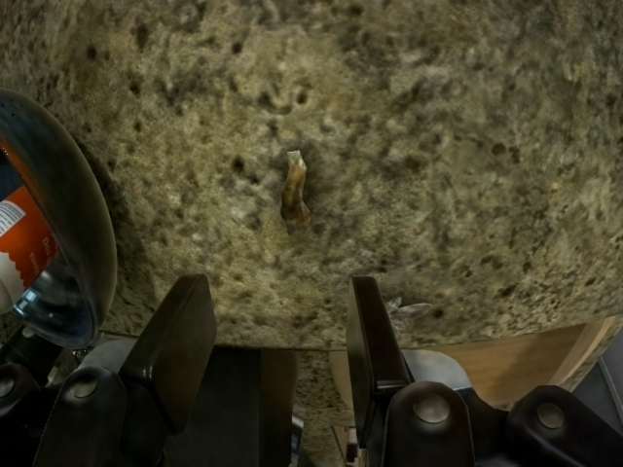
How much more forward travel do the fingers need to be level with the point at column 535, row 101? Use cm. Round it.
5

Which way and how far, on each of its three axes, should the hand travel to reach the point at column 398, row 9? Use cm. Round it.
4 to the right; 9 up; 6 forward

What lateral offset separates the point at column 535, row 101 from the gripper's fingertips? Use cm. Round it.
11 to the right

